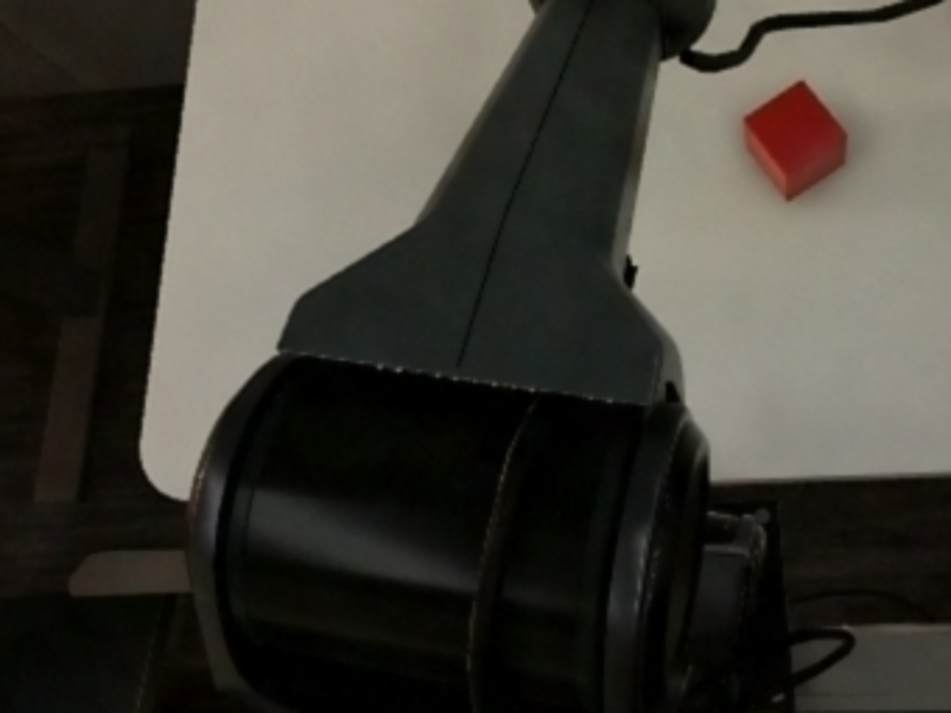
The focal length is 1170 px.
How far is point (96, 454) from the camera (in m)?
1.590
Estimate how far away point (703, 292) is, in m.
0.765
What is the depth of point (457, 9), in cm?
87.0
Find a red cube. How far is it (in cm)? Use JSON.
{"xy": [815, 138], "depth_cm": 73.8}
